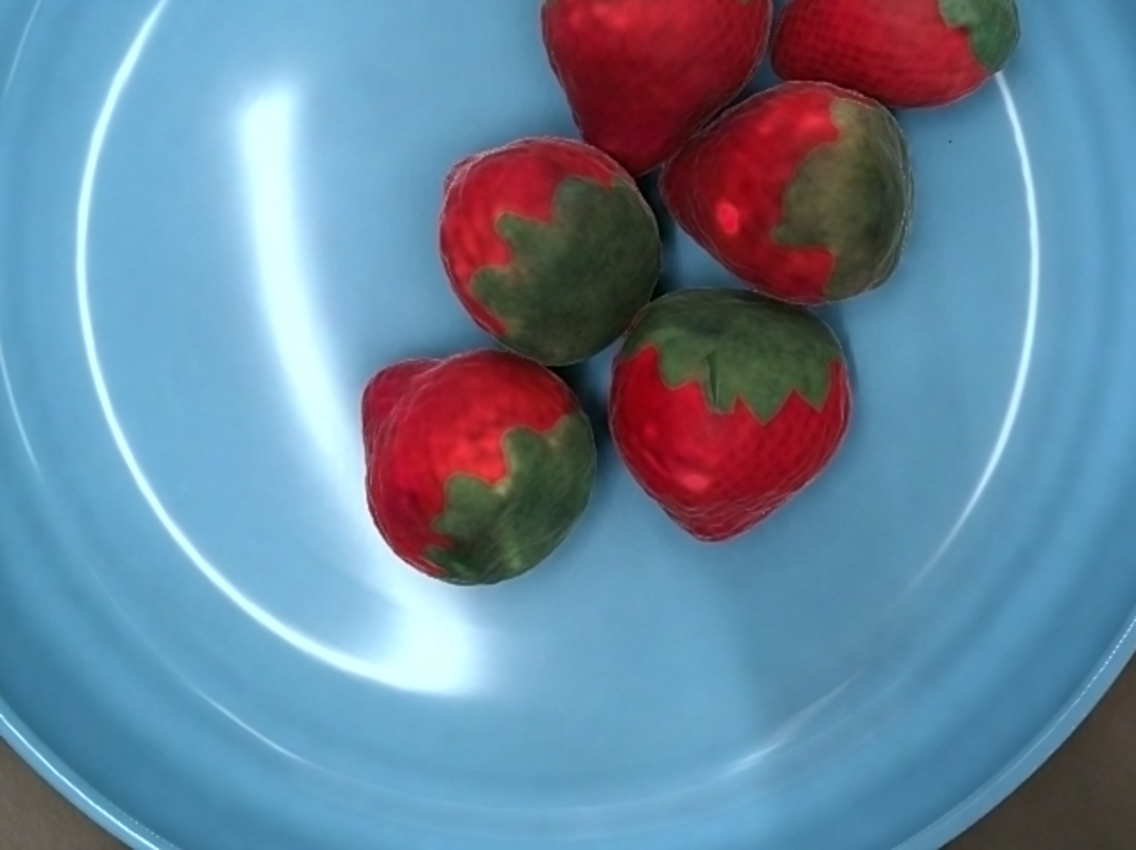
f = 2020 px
teleop here, will the strawberry at (825,205) fit between the pads at 2 in open?
Options: Yes | No
Yes
Could you estimate how far the red strawberry at (571,238) is from the camera?
Options: 10 in | 5 in
10 in
How wide do my fingers need to spread to hold the red strawberry at (571,238)? Use inches.
1 in
Give me the range from the camera to the strawberry at (825,205).
Options: 7 in | 16 in | 11 in | 24 in
11 in
